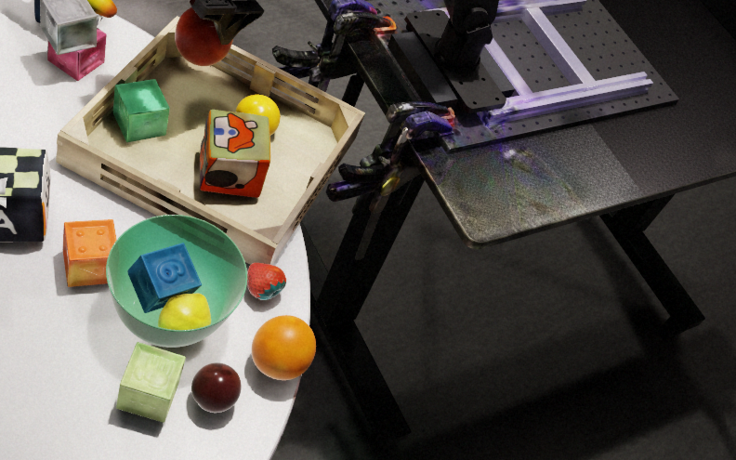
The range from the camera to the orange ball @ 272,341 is 41in.
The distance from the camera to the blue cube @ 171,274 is 41in.
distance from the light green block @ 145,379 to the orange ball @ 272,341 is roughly 6in
